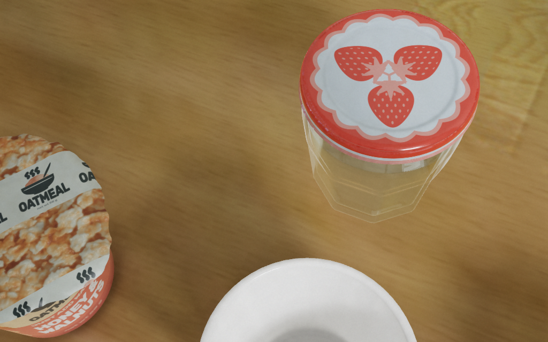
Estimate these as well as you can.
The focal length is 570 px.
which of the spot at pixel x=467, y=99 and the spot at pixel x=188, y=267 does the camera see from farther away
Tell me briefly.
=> My answer is the spot at pixel x=188, y=267.
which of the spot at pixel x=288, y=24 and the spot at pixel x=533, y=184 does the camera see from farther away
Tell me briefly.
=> My answer is the spot at pixel x=288, y=24.
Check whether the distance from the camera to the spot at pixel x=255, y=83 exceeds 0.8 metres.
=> No
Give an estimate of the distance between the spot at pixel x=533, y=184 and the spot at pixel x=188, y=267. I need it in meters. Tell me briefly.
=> roughly 0.204 metres
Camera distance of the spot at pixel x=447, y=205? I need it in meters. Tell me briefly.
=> The camera is 0.330 metres from the spot at pixel x=447, y=205.
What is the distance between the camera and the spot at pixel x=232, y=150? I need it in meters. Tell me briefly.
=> I'd estimate 0.357 metres.
